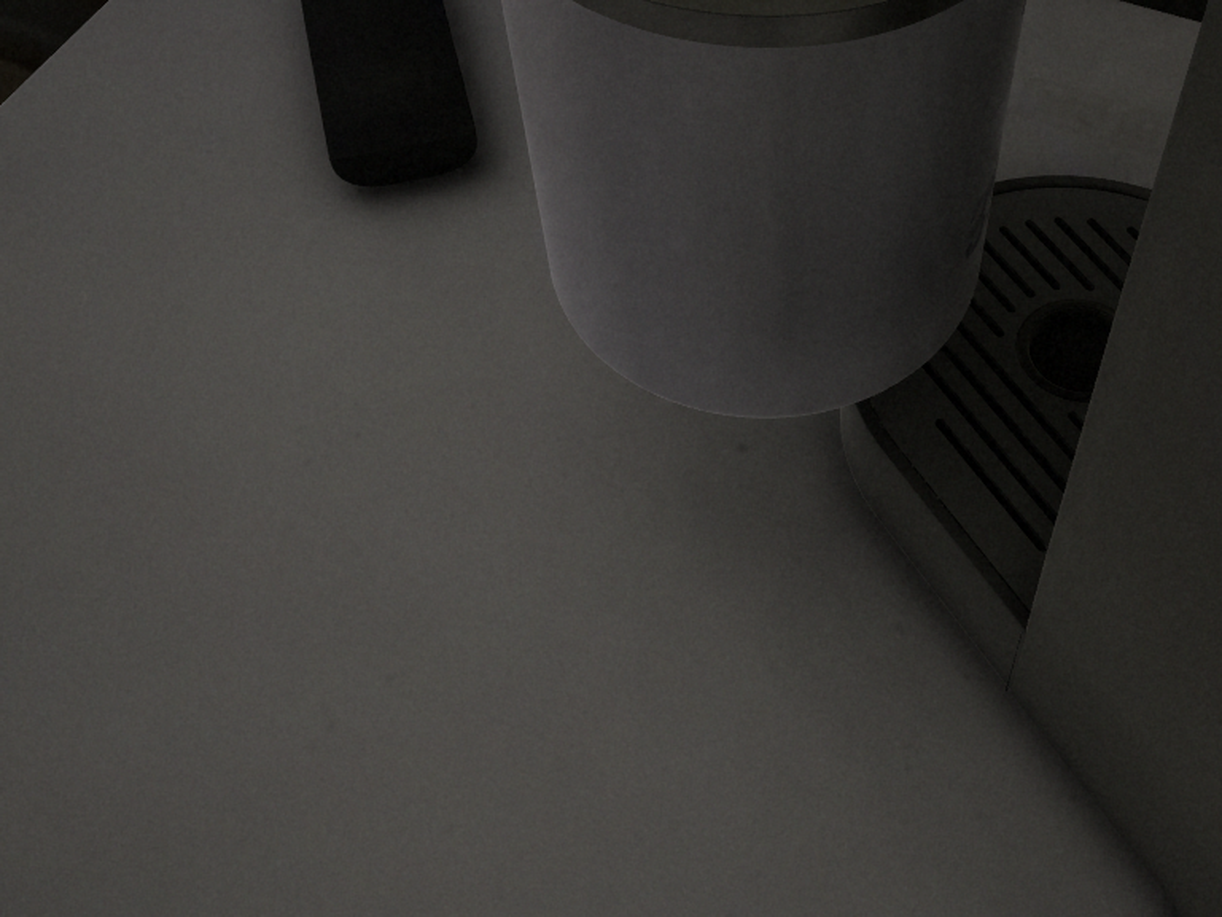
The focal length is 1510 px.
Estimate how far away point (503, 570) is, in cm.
33.4
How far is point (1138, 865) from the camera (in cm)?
29.9
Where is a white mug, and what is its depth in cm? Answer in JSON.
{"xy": [817, 139], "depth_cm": 22.7}
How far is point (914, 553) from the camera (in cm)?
33.0
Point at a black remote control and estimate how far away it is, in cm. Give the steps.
Pixel: (422, 109)
Endpoints: (318, 97), (461, 72)
Size in the image = √((461 - 318)² + (97 - 72)²) = 145 px
True size ≈ 3.8 cm
Distance = focal length × true size / size in the image = 1510 × 3.8 / 145 = 39.6 cm
